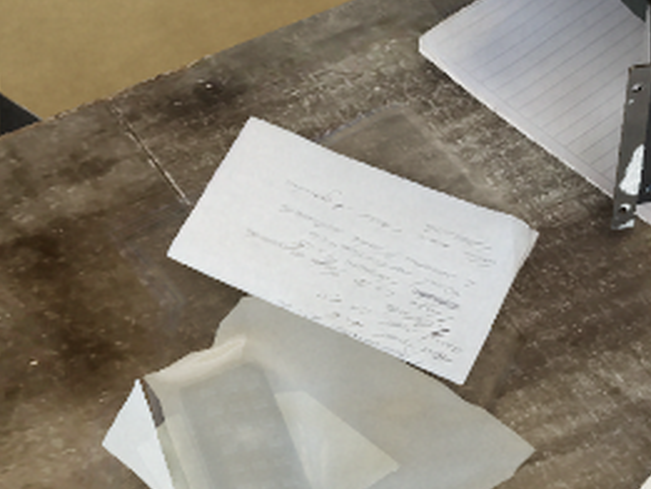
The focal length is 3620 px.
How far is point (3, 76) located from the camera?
3061 mm

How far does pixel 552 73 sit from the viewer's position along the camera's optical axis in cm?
177.3

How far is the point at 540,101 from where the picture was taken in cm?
176.0

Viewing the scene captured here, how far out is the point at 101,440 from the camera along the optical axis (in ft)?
5.29

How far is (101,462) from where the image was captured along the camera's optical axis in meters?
1.60

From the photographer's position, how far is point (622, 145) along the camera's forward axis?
1661mm

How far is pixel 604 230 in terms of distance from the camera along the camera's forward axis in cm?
170.6

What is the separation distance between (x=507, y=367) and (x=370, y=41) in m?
0.22

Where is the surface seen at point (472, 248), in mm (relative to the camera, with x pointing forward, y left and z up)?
(1691, -69, -2)

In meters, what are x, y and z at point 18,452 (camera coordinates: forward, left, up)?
(1.607, 0.137, -0.093)

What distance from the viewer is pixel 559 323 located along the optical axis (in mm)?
1666

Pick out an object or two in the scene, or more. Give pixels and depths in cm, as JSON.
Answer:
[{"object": "translucent plastic bag", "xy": [327, 475], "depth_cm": 158.6}, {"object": "handwritten note", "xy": [318, 203], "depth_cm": 169.5}]
